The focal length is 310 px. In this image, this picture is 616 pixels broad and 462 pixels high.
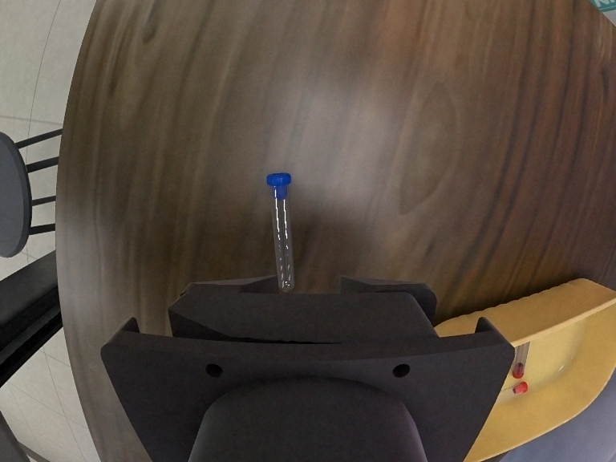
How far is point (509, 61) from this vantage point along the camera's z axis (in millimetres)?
172

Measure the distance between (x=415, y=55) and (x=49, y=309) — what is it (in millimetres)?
650

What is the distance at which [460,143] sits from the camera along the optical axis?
191 millimetres

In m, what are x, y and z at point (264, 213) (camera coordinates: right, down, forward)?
(-0.029, -0.011, 0.203)

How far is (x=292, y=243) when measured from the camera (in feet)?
0.686

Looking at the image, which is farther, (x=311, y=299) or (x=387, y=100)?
(x=387, y=100)

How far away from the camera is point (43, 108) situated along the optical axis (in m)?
0.820

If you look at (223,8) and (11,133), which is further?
(11,133)

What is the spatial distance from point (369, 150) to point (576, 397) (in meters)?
0.361

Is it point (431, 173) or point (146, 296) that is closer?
point (431, 173)

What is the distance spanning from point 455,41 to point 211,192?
202 millimetres

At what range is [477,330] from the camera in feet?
0.230

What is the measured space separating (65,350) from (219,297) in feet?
5.567

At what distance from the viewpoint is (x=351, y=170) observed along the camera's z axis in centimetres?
19.6

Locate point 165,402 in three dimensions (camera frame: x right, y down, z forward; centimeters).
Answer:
(-3.5, 4.3, 6.3)

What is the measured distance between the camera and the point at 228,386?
6.0cm

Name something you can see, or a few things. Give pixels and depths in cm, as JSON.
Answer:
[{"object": "blue capped test tube", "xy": [286, 285], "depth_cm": 20.6}, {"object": "red capped test tube", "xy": [520, 354], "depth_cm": 23.4}]

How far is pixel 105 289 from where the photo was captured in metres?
0.218
